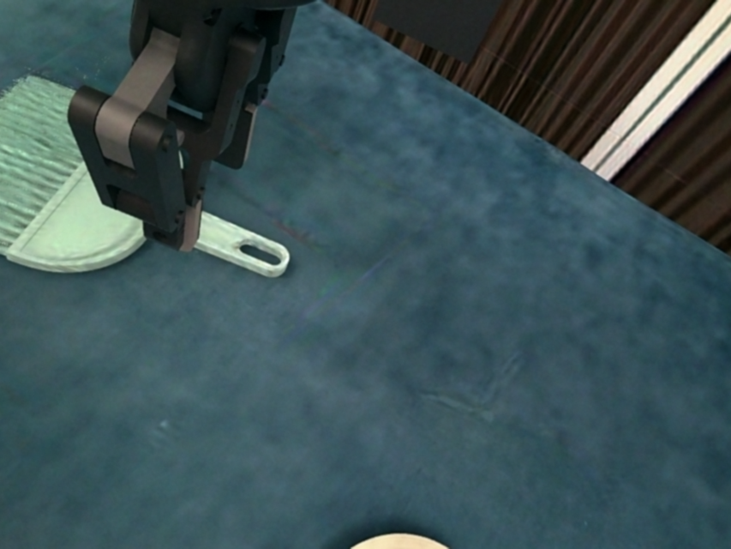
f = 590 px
which is nearer, point (80, 136) or point (56, 315)
point (80, 136)
If you measured straight from point (698, 421) to point (516, 409) with a ruler, what would you get?
13.8 cm
82 cm — is point (516, 409) closer than that to the camera?
yep
